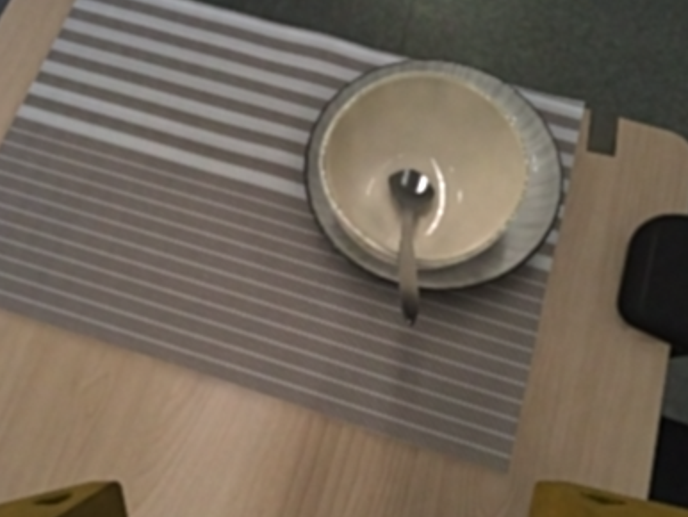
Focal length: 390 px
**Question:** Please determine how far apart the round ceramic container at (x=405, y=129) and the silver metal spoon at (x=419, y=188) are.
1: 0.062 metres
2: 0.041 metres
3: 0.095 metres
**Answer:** 2

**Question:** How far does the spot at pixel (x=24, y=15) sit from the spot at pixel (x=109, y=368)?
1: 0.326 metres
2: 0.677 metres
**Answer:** 1

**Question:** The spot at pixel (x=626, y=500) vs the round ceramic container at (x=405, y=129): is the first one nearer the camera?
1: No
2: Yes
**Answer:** 2

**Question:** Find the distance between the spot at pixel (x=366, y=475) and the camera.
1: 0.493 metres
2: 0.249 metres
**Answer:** 2

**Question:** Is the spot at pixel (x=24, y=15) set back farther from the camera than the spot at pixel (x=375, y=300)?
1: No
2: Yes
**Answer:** 2

